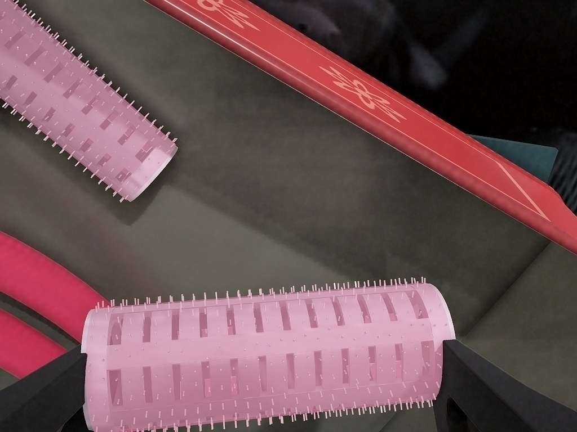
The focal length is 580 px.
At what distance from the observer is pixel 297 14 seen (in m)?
0.157

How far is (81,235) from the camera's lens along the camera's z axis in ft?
0.604

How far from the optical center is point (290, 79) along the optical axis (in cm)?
10.4

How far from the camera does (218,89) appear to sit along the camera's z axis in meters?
0.163

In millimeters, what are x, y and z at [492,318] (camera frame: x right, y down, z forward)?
(66, 33, 189)

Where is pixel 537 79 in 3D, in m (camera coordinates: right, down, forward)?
(0.070, -0.038, 0.164)

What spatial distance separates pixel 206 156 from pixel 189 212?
0.020 m

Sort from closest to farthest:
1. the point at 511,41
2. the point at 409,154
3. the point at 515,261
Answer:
the point at 409,154 → the point at 511,41 → the point at 515,261

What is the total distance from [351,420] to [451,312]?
0.191 ft

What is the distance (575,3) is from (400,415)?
0.475 feet

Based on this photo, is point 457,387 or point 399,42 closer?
point 457,387

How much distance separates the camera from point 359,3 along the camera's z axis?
0.510 ft

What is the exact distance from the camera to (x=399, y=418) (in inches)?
8.27

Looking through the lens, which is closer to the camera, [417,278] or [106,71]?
[106,71]

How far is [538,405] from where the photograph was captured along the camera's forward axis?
0.091 m

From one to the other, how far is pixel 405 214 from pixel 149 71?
8.7 cm

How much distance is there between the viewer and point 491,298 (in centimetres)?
19.2

